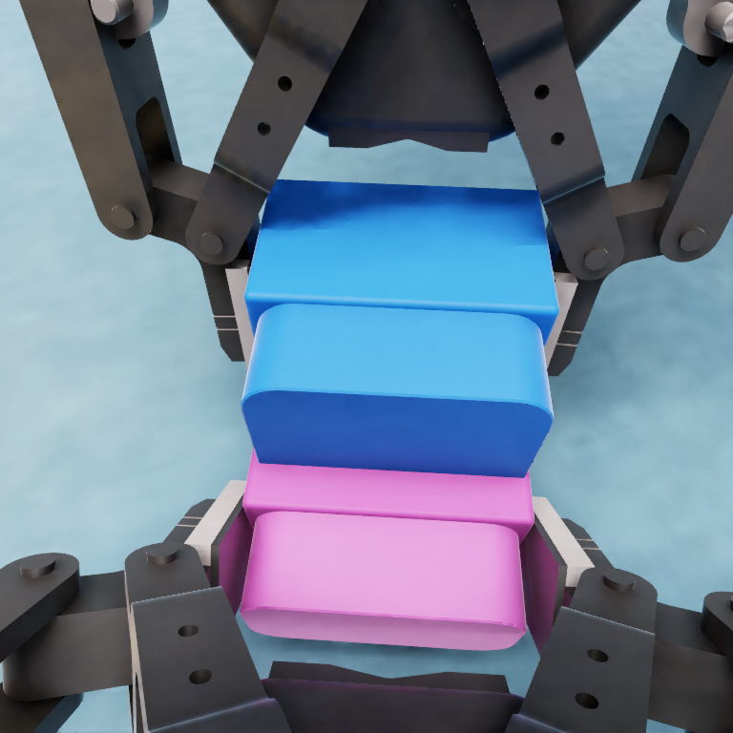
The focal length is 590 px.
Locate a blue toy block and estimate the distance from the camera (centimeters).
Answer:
[356, 296], 11.7 centimeters

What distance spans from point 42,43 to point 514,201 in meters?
0.098

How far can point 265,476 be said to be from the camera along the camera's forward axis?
0.129 m

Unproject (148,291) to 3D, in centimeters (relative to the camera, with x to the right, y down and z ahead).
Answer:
(-8.3, -2.9, 22.6)

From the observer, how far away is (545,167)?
110 millimetres

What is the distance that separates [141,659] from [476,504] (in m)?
0.076

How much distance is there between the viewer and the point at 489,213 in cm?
13.1

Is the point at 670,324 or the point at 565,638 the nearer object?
the point at 565,638

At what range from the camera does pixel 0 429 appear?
191 mm

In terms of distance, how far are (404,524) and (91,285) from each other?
16.6cm

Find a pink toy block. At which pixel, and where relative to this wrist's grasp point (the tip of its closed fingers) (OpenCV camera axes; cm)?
(405, 542), offset (0.4, -0.3, -2.2)

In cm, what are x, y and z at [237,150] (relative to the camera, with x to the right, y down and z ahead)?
(-2.4, -4.0, 11.1)

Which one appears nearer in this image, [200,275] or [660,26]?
[200,275]

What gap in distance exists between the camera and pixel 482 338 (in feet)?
0.369

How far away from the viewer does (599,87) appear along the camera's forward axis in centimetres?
31.4

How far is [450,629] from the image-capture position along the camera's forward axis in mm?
120

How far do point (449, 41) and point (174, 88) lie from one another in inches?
9.95

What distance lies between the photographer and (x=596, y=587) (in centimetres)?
9.8

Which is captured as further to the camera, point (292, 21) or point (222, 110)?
point (222, 110)
